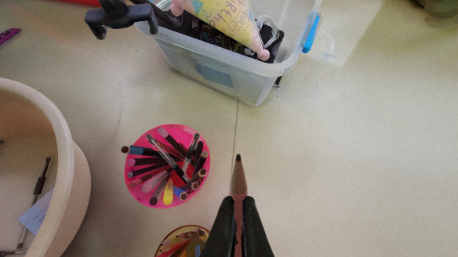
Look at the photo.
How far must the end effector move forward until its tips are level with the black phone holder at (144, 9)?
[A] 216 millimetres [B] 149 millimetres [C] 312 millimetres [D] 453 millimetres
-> [A] 216 millimetres
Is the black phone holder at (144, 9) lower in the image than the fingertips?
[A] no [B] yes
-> [A] no
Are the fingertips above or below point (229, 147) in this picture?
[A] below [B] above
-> [A] below
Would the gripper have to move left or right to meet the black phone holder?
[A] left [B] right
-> [A] left
